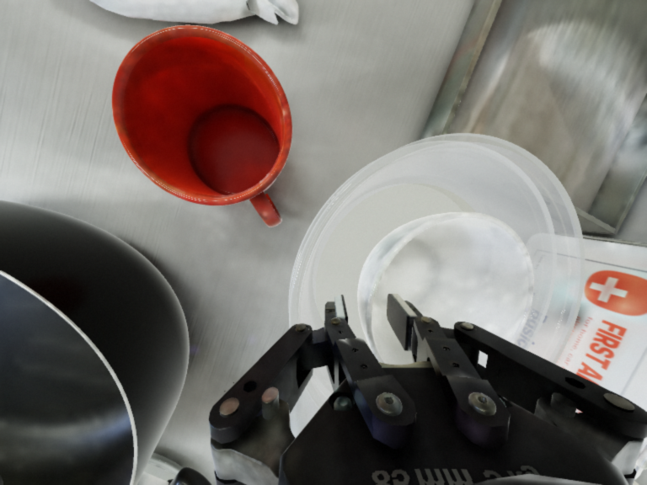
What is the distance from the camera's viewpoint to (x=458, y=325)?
0.112 meters

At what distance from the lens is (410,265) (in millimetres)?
218

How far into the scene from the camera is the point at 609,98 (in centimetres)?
25.8

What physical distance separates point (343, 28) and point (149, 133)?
0.188 meters

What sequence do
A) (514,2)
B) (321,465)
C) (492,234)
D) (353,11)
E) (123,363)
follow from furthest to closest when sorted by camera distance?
(514,2)
(353,11)
(492,234)
(123,363)
(321,465)

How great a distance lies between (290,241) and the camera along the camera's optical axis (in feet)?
0.723

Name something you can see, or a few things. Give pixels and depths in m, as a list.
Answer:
- red mug (232, 121): 0.190 m

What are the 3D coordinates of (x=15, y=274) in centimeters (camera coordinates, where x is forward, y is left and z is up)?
(9.6, 13.5, -1.4)

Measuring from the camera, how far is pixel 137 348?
127 mm

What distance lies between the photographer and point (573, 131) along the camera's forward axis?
0.256 m

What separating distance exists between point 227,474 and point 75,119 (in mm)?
257

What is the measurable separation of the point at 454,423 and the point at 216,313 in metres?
0.214

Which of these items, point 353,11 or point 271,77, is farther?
point 353,11

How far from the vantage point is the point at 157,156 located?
135 mm

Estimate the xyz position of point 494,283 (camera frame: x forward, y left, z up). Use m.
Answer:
(0.182, -0.142, -0.034)

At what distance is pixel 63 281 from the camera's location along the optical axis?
0.358 ft

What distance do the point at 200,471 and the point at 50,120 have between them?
1.208 feet

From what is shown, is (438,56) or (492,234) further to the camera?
(438,56)
